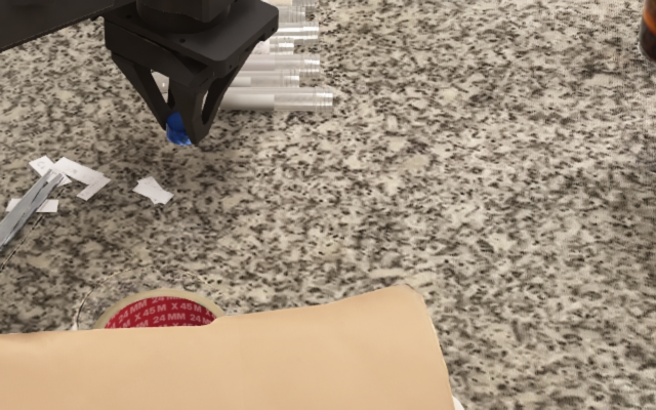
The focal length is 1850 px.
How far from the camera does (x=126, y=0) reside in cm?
103.0

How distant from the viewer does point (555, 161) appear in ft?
4.096

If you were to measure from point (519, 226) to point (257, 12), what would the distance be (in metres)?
0.226

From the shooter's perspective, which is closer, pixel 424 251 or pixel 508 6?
pixel 424 251

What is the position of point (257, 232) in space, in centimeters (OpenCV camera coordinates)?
(-4.5, 1.8, 119.3)

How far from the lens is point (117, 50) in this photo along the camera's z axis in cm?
113.2

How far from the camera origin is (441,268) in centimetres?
117.4

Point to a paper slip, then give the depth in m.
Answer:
(79, 170), 1.229 m

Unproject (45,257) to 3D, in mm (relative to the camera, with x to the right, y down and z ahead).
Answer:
(-179, 34, 1173)

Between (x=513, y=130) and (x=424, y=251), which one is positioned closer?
(x=424, y=251)

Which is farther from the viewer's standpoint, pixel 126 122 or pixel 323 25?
pixel 323 25

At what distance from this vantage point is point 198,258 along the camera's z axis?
1.175 meters

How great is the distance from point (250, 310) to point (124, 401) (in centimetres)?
19.6

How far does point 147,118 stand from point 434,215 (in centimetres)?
21.4

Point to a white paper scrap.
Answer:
(158, 196)

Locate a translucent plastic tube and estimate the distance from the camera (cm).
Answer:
[294, 98], 126.8 cm

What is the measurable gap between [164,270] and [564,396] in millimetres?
263

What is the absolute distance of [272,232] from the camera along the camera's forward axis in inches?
47.00

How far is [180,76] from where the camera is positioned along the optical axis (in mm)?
1113

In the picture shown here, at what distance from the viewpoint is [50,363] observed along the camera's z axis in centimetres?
97.9
